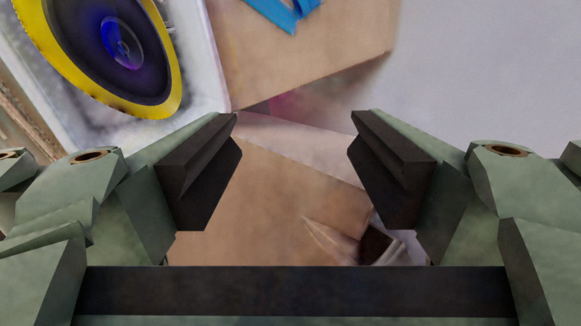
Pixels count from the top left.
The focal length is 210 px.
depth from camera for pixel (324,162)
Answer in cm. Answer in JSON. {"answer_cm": 16.4}
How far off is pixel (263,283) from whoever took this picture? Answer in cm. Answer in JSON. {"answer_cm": 2.2}
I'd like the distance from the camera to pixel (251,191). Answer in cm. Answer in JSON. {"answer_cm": 18.4}
